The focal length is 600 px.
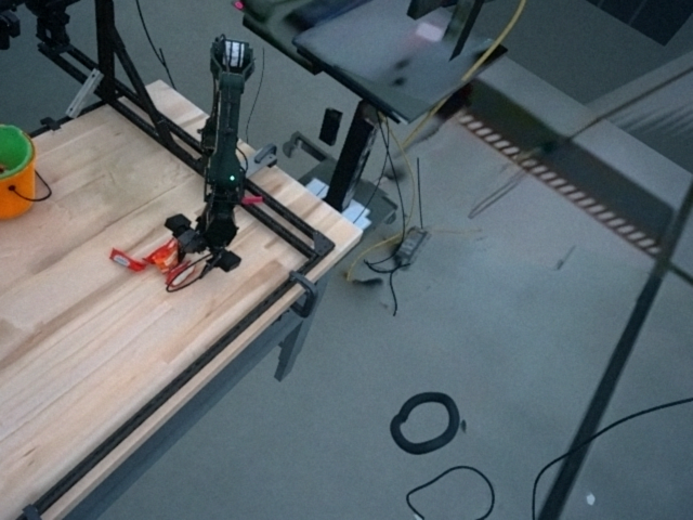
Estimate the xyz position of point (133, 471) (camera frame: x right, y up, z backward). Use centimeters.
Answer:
(-48.1, -47.8, -135.4)

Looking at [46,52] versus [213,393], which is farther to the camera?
[46,52]

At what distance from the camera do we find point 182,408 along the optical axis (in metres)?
1.439

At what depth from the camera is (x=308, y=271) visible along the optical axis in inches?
56.20

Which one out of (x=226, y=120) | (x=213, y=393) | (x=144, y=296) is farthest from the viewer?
(x=213, y=393)

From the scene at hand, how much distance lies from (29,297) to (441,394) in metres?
1.423

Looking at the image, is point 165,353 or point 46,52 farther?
point 46,52

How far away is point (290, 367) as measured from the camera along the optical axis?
215.8 cm

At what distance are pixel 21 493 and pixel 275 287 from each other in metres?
0.633

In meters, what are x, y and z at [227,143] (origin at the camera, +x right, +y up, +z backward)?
(-0.236, 0.232, -1.194)

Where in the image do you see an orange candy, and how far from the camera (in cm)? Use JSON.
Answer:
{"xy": [171, 255], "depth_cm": 132.9}

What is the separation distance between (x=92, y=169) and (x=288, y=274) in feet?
1.804

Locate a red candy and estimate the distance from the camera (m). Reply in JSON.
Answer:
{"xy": [139, 267], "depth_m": 1.315}

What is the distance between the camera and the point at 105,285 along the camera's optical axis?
128.4 centimetres

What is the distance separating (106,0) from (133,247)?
57.2cm

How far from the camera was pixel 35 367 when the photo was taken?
1140 mm

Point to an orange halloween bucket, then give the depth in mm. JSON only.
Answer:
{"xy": [23, 183], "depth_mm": 1269}

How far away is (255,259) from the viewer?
1.425 metres

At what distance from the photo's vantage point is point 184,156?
5.017 feet

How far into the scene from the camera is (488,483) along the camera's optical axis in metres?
2.146
